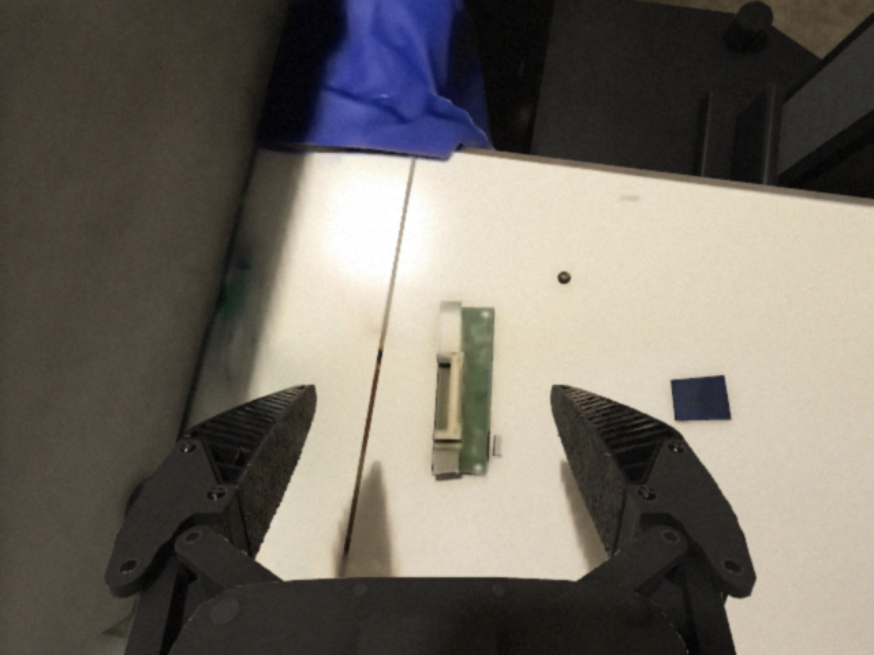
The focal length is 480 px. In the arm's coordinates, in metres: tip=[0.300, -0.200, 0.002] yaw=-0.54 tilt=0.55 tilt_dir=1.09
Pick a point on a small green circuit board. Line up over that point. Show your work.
Small green circuit board: at (473, 378)
Where the gripper would land: (438, 377)
Offset right in the picture ≈ 0.020 m
Offset up in the picture ≈ 0.000 m
Picture right, in the arm's axes = (cos(yaw), sin(yaw)) = (cos(-0.54), sin(-0.54)) = (0.858, -0.514)
Picture up, in the arm's axes = (-sin(yaw), cos(yaw)) = (0.514, 0.858)
Move = offset right * picture right + offset up * picture up = 0.020 * (0.858, -0.514) + 0.000 * (0.514, 0.858) = (0.017, -0.010) m
Goal = tip + move = (0.300, -0.200) + (0.017, -0.010) = (0.317, -0.210) m
Length of the move = sqrt(0.017^2 + (-0.010)^2) = 0.01972 m
Lined up before the move (within 0.02 m)? 0.01972 < 0.02, so yes
